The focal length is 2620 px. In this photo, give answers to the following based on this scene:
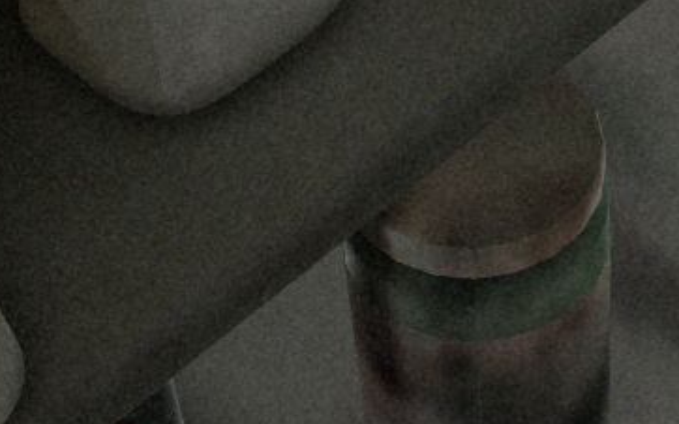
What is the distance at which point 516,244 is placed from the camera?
57.8 cm

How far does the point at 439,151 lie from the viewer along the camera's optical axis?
487mm

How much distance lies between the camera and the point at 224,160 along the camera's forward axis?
47.2 centimetres

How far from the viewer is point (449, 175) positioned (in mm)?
590

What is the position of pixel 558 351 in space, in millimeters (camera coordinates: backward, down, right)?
(-613, 33, 51)

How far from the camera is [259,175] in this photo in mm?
469

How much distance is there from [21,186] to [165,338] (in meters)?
0.041

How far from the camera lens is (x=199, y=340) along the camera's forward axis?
46.4 cm

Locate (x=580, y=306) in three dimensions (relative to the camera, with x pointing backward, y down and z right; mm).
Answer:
(-608, 22, 56)

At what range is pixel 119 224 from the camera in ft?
1.525

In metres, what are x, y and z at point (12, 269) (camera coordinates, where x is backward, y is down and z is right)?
(-0.460, 0.010, -0.057)

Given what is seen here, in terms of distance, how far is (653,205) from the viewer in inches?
25.02

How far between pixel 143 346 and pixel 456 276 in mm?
147

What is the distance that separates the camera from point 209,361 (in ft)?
2.500
